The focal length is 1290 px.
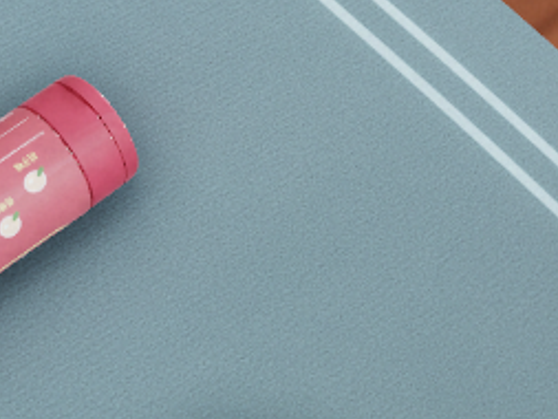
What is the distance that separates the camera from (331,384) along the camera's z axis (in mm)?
353

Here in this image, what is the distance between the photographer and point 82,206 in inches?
13.74

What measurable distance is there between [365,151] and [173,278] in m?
0.07

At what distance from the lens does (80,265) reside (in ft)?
1.18

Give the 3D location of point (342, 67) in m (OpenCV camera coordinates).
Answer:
(0.020, -0.044, 0.401)

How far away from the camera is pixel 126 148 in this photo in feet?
1.15

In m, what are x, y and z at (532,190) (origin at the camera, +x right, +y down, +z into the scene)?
(0.076, -0.005, 0.390)

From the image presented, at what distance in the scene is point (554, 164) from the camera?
39.6 cm

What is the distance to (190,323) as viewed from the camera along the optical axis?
35.6cm

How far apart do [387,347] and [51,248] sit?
98 mm

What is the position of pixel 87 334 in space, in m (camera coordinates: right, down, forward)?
(-0.052, 0.034, 0.350)

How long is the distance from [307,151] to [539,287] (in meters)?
0.08

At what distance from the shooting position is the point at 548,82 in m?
0.41

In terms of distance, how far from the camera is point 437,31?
41.4 centimetres

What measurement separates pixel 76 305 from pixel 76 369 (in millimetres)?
19

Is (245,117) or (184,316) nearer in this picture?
(184,316)

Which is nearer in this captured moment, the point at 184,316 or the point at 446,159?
the point at 184,316

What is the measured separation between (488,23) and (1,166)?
6.74 inches

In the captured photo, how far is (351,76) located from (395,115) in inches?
0.74

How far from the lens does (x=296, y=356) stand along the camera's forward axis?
356mm
